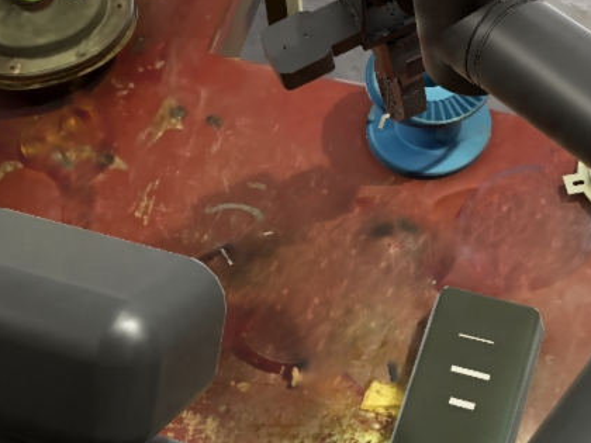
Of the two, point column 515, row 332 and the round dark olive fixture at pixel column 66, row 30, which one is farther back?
the round dark olive fixture at pixel column 66, row 30
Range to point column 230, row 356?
roughly 1.19 m
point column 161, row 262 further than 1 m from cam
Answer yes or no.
no
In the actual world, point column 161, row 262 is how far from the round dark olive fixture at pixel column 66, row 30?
roughly 0.81 m
